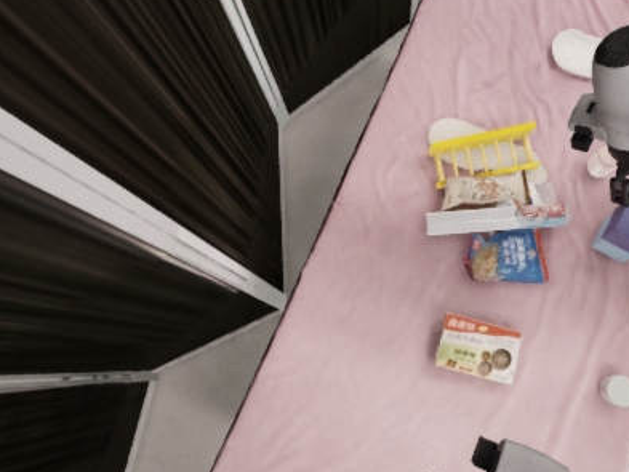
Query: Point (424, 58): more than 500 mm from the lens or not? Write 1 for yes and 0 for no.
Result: 1
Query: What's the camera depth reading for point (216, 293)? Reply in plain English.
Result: 1278 mm, roughly.
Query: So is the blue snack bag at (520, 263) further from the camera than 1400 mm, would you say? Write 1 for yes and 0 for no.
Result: 0
